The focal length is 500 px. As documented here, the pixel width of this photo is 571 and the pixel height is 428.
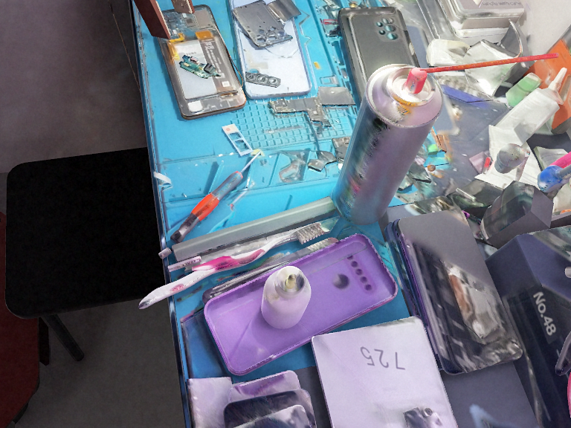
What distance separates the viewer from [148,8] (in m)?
0.485

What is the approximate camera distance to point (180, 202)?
19.50 inches

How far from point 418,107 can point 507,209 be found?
6.61 inches

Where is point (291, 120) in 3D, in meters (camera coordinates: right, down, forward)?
(0.007, -0.104, 0.554)

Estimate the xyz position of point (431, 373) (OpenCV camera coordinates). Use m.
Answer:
(0.122, 0.133, 0.418)

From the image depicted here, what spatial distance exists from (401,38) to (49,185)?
2.218 feet

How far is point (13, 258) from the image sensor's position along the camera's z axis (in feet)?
2.805

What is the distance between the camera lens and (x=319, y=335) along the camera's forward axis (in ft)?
1.392

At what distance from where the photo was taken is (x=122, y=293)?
0.848m

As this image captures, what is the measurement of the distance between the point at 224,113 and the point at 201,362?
267 mm

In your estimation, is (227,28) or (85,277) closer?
(227,28)

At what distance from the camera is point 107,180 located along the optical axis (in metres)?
0.940

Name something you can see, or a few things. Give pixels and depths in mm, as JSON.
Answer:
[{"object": "small green circuit board", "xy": [210, 70], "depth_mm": 557}, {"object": "dark grey plate", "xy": [279, 10], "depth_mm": 616}, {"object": "grey bar", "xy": [256, 236], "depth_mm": 472}, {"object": "opened phone", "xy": [188, 30], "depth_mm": 587}]

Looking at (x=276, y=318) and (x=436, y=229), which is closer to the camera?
(x=276, y=318)

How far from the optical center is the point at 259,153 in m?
0.515

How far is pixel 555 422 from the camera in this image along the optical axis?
0.412 m

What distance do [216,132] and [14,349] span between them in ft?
2.310

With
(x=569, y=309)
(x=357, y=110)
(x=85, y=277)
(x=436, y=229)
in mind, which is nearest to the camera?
(x=569, y=309)
